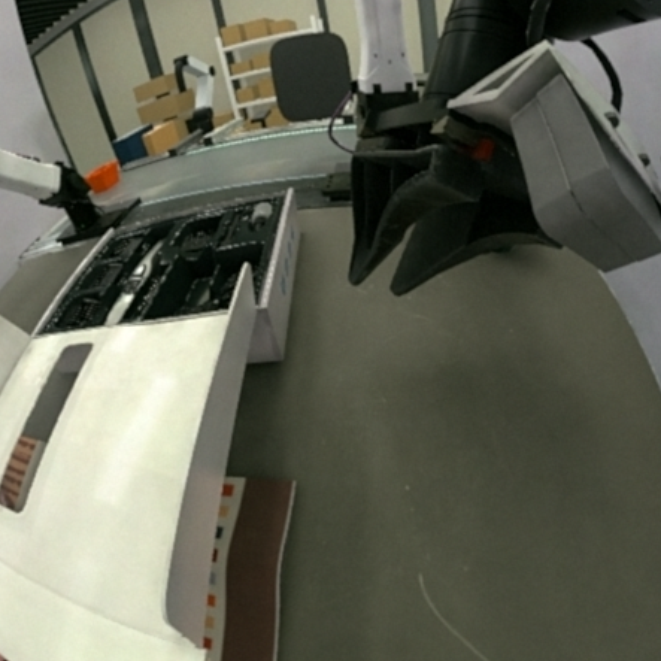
The 3D distance between the spot at 346,243 and the white hair clipper box near 66,570 comes to 39.6 cm.
The 3D distance between the spot at 546,554 and the spot at 103,196 comes to 112.7 cm.
The 3D distance between the spot at 320,141 and the spot at 75,423 comes to 76.1 cm.
The 3D distance between the spot at 570,522 and the spot at 491,8 comes to 28.4 cm.
The white hair clipper box near 66,570 is at a depth of 10.8 cm.
The spot at 491,8 appears at a camera distance of 8.9 cm.
